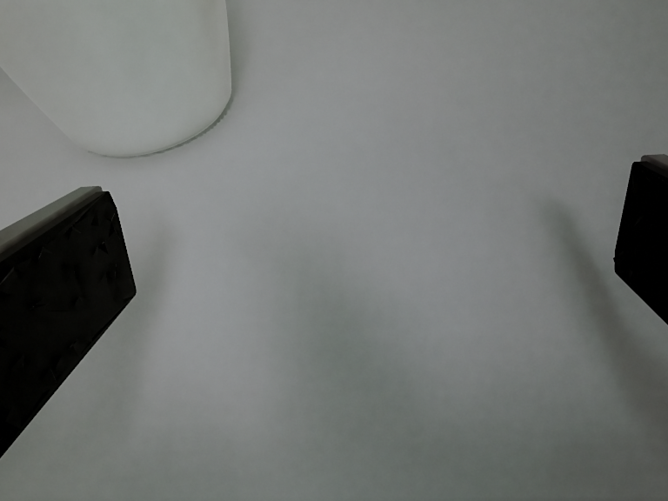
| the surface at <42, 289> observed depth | 2.9 inches |
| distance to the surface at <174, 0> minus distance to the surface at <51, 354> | 2.2 inches |
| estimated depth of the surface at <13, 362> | 2.7 inches |
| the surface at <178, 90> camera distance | 5.8 inches |
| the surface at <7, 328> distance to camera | 2.6 inches |
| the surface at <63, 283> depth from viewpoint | 3.1 inches |
